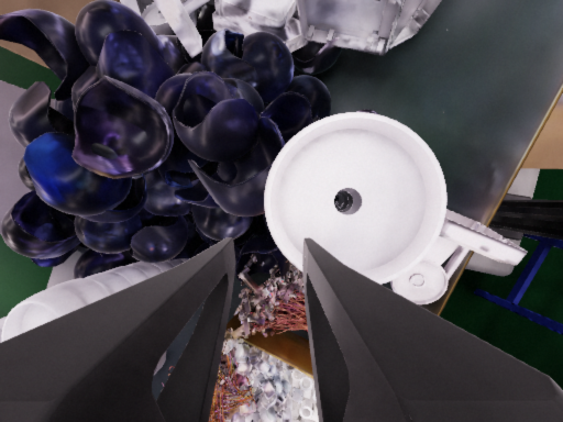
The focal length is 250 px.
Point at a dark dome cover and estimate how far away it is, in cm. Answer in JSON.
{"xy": [113, 117], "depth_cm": 30.6}
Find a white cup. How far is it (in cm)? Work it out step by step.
Location: (394, 229)
Opposite edges: (267, 180), (446, 210)
Size in the image = sqrt((446 - 267)**2 + (210 - 180)**2) = 181 px
True size ~ 9.3 cm
Depth = focal length * true size / size in the image = 250 * 9.3 / 181 = 12.8 cm
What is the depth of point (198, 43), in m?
0.350
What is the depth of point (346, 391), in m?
0.068
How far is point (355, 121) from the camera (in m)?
0.132
